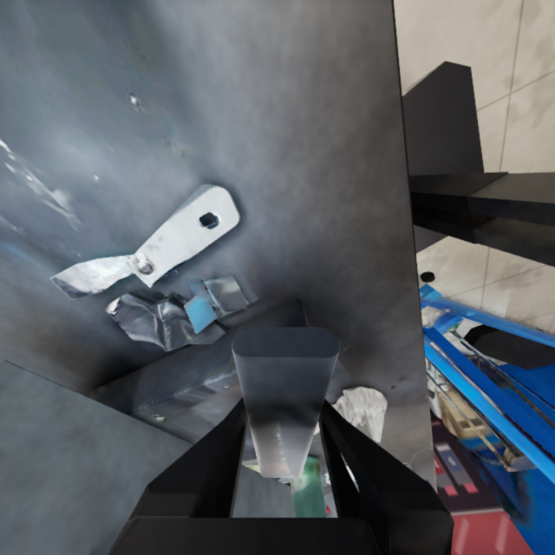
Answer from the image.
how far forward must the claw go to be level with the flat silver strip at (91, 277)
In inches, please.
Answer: 1.0 inches.
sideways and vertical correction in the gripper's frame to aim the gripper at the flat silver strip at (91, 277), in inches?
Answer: 6.2 inches left / 3.5 inches up.
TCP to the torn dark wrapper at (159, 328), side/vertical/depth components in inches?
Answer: 4.7 inches left / 1.4 inches up / 1.9 inches forward.
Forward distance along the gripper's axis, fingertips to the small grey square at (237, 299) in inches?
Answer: 1.8 inches.
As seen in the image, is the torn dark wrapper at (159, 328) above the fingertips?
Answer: Yes.
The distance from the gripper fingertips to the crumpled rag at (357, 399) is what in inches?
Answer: 6.5 inches.
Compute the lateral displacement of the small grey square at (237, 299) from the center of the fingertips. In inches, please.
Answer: 1.7 inches left.
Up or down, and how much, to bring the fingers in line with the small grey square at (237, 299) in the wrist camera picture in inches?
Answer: 2.6 inches up.
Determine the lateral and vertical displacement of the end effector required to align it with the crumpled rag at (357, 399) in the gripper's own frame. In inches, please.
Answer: 4.1 inches right / 3.4 inches down.
